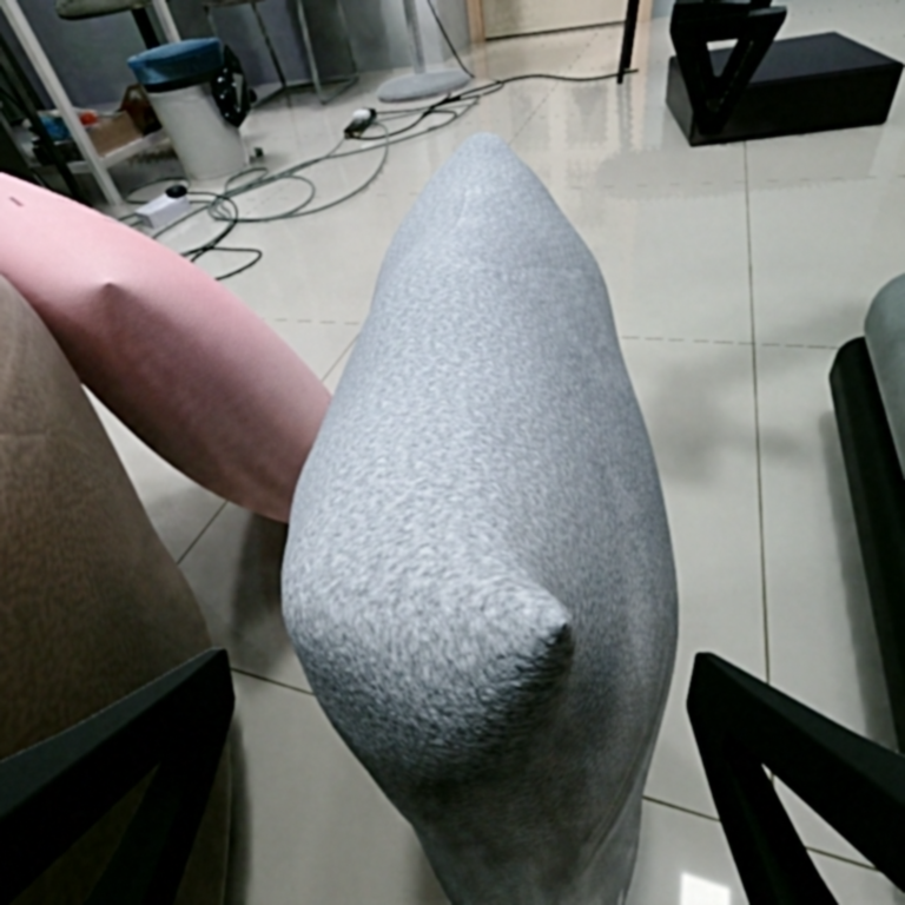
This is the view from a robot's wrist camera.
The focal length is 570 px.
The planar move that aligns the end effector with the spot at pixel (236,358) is 14.9 cm left and 0.2 cm up.
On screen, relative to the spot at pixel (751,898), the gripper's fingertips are higher.
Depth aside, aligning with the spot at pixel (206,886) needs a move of 14.7 cm left and 27.8 cm down.
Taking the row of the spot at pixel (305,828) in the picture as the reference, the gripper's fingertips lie above it.
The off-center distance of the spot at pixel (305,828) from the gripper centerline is 11.4 cm left.
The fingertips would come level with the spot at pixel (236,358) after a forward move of 29.1 cm.
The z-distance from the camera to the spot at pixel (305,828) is 43.0 cm.
